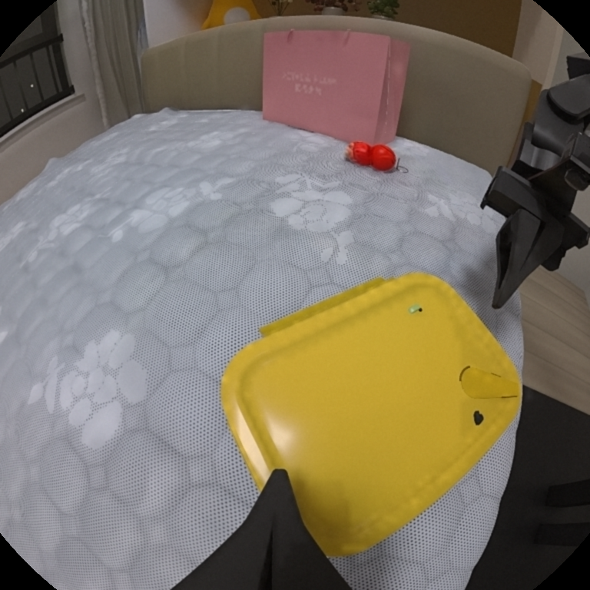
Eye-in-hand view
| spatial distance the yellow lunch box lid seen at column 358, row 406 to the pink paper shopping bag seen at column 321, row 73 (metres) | 0.62 |
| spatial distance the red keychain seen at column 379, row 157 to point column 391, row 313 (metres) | 0.35 |
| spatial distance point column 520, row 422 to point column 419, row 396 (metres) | 0.55 |
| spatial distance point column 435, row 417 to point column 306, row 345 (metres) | 0.09 |
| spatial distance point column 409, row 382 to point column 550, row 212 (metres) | 0.19 |
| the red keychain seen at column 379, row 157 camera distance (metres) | 0.40 |
